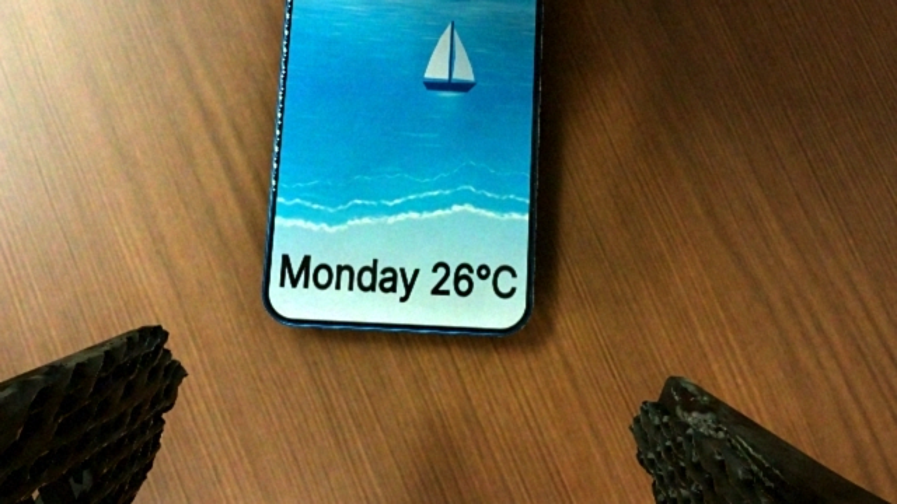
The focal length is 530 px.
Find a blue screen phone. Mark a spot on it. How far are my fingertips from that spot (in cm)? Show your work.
Where the fingertips would meet: pixel (409, 380), depth ≈ 9.9 cm
Blue screen phone: pixel (425, 114), depth ≈ 15.5 cm
Forward = object depth - fingertip depth = 15.5 - 9.9 = 5.6 cm
Right of the fingertips ≈ 0.0 cm
Down from the fingertips ≈ -6.4 cm
Straight-line distance = sqrt(forward^2 + right^2 + down^2) = sqrt(5.6^2 + 0.0^2 + (-6.4)^2) = 8.5 cm
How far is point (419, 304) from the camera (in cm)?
15.0
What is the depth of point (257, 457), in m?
0.152
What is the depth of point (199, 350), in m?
0.154
